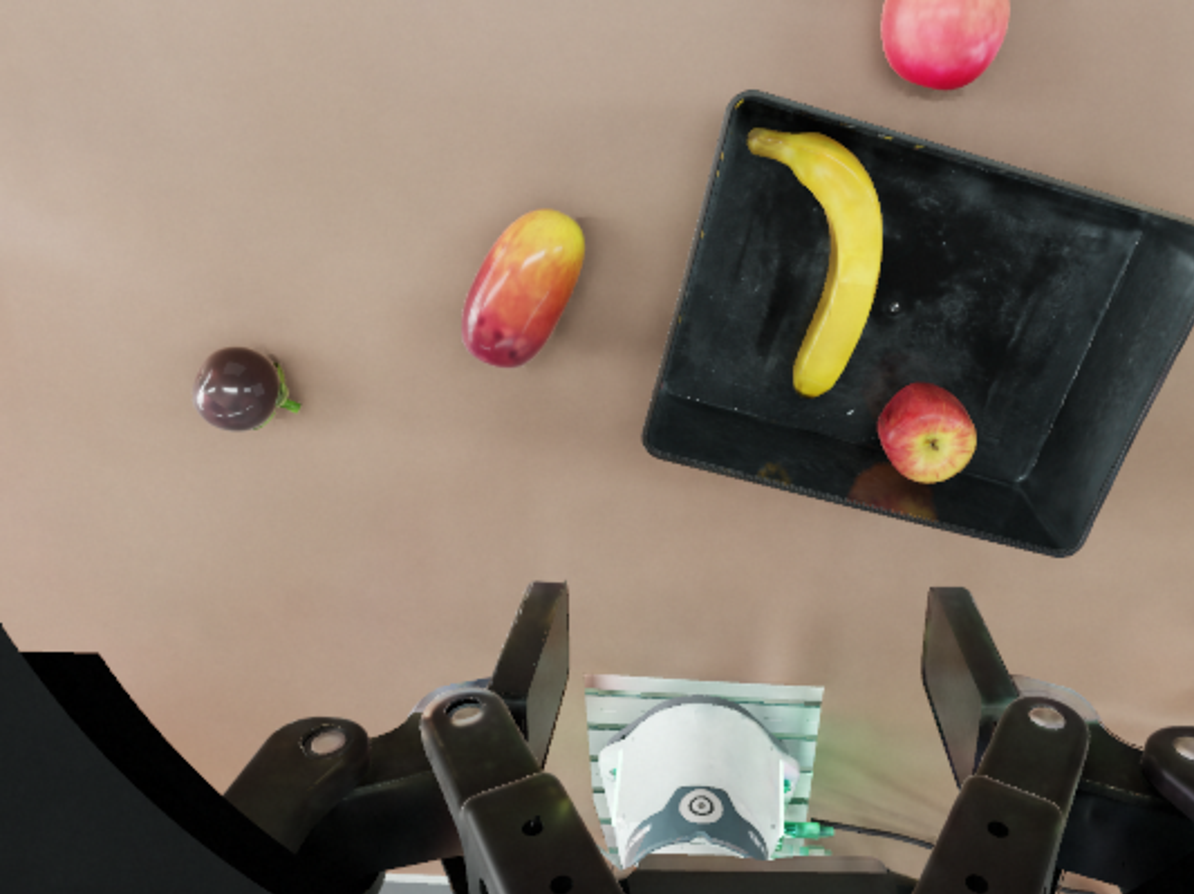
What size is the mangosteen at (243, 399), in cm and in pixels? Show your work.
Actual size ~ 6.2 cm
Endpoints: (221, 349), (257, 429)
Apparent size = sqrt((257 - 221)**2 + (429 - 349)**2) = 88 px
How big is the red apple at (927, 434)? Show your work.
Actual size ~ 7.3 cm
Endpoints: (896, 392), (956, 472)
Apparent size = sqrt((956 - 896)**2 + (472 - 392)**2) = 100 px
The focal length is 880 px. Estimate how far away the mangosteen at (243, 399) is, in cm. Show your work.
Depth = focal length * actual size / apparent size = 880 * 6.2 / 88 = 62.0 cm
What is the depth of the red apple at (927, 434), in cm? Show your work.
Depth = focal length * actual size / apparent size = 880 * 7.3 / 100 = 64.2 cm
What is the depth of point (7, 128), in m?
0.62
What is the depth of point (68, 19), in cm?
58.9
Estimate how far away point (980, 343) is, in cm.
67.4
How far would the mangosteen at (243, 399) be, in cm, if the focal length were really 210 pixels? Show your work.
Depth = focal length * actual size / apparent size = 210 * 6.2 / 88 = 14.8 cm
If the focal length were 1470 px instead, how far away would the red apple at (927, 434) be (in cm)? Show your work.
Depth = focal length * actual size / apparent size = 1470 * 7.3 / 100 = 107.3 cm
